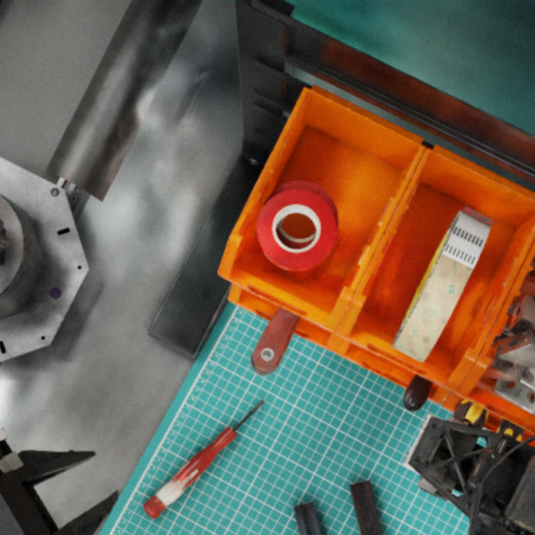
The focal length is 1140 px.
(1) How wide does the hand have to open to take the red tape roll at column 284, row 254?
Solution: 2.3 in
